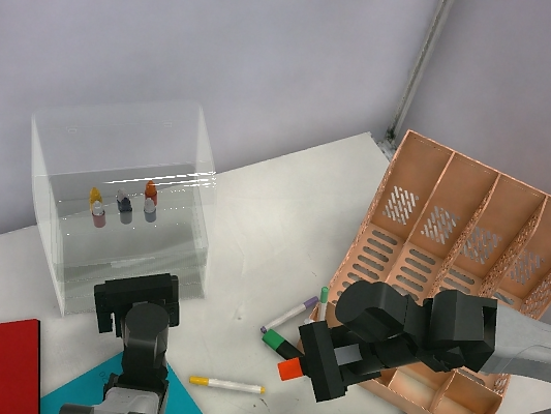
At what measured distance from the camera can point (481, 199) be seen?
111.3 cm

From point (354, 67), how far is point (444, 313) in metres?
0.703

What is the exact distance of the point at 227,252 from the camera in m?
1.219

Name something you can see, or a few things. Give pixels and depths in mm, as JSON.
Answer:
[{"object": "orange plastic desk file rack", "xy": [499, 198], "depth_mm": 1092}, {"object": "clear box", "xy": [134, 219], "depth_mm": 915}, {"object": "white pen", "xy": [275, 321], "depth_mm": 1130}]

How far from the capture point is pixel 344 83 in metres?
1.325

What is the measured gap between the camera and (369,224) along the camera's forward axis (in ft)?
4.236

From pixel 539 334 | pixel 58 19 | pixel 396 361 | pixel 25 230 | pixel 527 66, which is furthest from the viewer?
pixel 25 230

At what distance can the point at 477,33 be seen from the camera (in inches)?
47.01

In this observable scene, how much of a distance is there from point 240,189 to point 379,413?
1.677 feet

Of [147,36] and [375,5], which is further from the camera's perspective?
[375,5]

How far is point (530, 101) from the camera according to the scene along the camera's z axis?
1.123 m

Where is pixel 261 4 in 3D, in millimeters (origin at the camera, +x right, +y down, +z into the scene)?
(-24, -334, 1063)

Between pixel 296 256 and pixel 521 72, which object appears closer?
pixel 521 72

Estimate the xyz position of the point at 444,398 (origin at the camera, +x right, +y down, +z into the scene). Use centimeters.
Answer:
(28.5, 32.5, 109.8)

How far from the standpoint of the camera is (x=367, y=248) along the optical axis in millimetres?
1269

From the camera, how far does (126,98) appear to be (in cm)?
109.1

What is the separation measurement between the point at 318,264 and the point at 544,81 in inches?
19.92

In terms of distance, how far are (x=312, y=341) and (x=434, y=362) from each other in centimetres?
14.0
